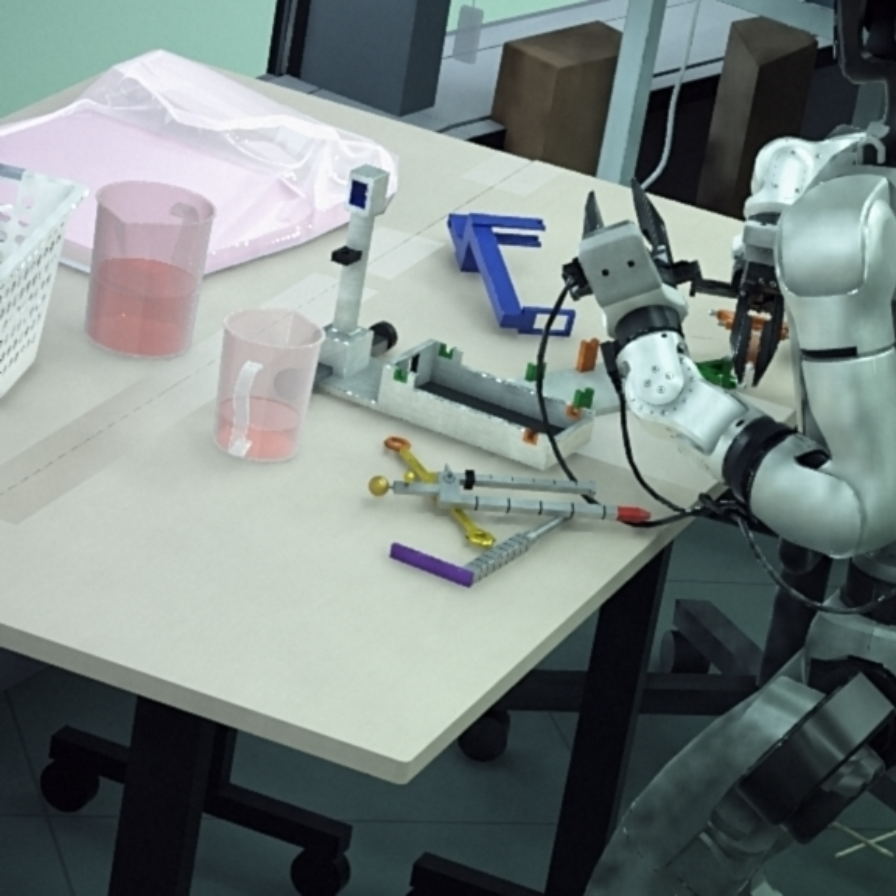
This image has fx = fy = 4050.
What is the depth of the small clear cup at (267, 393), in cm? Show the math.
Physical size ≈ 11.9 cm
Edge pixels: (262, 461), (275, 308)
Apparent size = √((275 - 262)² + (461 - 308)²) = 154 px
Depth = focal length · physical size / apparent size = 4050 · 11.9 / 154 = 313.0 cm
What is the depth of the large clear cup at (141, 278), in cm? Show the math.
Physical size ≈ 14.4 cm
Edge pixels: (126, 356), (160, 183)
Apparent size = √((160 - 126)² + (356 - 183)²) = 176 px
Depth = focal length · physical size / apparent size = 4050 · 14.4 / 176 = 331.4 cm
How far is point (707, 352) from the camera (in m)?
3.379
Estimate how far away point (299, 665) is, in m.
2.704
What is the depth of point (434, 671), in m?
2.731
